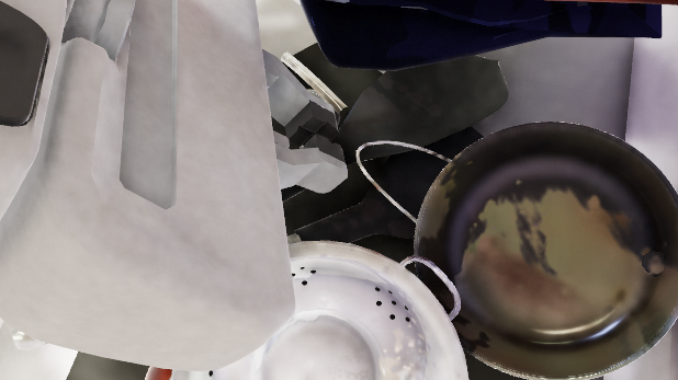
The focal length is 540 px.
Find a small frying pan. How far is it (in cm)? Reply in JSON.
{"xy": [589, 233], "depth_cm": 20.0}
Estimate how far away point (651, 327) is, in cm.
17.4
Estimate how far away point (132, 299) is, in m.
0.124
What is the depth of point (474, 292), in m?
0.216
